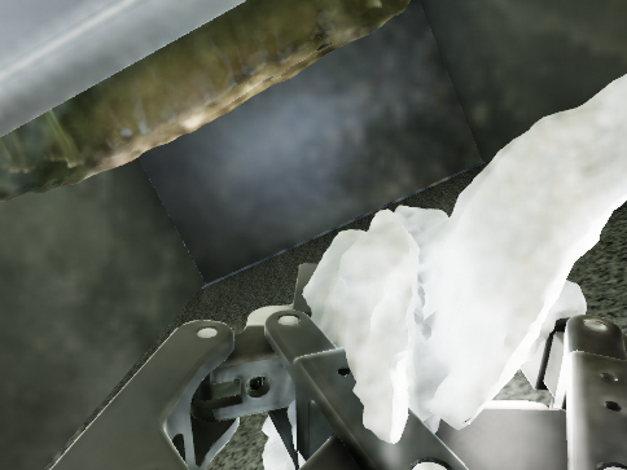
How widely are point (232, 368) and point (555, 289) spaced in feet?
0.229

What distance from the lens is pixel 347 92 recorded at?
0.636 meters

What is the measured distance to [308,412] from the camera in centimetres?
9.4

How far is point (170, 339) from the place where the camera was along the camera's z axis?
0.354 ft

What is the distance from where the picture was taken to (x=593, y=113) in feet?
0.294

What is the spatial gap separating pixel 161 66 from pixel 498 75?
303 mm

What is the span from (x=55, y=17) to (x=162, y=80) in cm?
42.7

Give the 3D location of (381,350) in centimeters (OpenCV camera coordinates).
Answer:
(1.2, 2.0, 8.5)

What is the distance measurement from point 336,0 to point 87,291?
0.342 metres

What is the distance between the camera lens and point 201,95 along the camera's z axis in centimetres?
45.1

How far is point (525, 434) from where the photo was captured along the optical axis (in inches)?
3.28

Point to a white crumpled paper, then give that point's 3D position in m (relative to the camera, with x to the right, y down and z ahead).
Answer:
(486, 315), at (0.028, 0.013, 0.080)

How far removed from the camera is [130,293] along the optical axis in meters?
0.518

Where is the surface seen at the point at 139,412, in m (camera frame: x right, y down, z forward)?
(-0.031, 0.031, 0.085)

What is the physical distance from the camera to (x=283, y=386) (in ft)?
0.382
